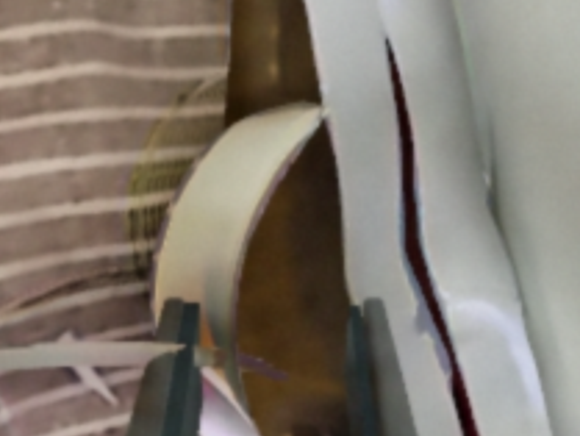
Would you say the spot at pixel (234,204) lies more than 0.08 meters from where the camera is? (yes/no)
Yes

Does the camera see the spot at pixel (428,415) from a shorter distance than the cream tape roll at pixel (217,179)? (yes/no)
No

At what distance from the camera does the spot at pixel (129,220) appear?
Roughly 14.8 centimeters

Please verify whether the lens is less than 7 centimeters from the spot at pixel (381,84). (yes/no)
No

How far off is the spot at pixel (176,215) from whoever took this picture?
Roughly 14.7 centimeters

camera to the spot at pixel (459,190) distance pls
Roughly 17.3 centimeters

